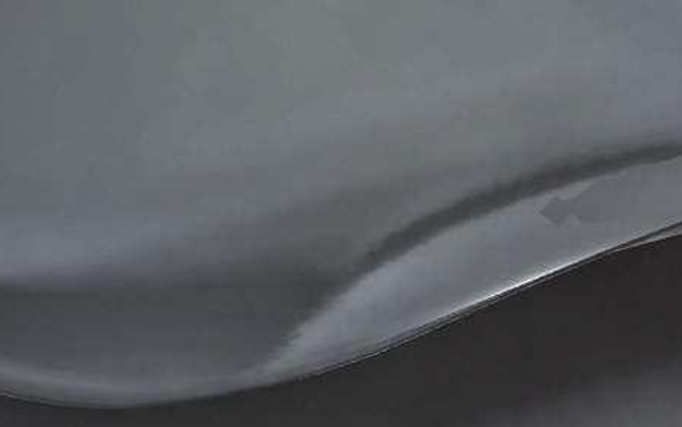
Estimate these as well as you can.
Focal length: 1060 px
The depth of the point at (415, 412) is 16 centimeters.
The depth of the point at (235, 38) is 17 centimeters.
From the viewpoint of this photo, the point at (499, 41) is 17 centimeters away.
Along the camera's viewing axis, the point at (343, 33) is 17 centimeters out.
